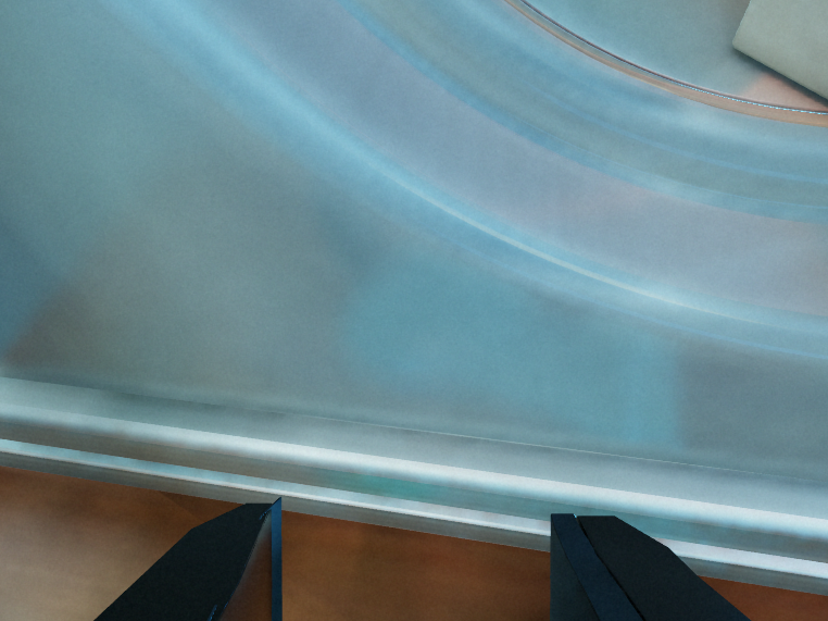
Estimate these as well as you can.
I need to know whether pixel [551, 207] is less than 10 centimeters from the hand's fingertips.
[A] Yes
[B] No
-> [A] Yes
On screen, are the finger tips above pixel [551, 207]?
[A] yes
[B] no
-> [B] no
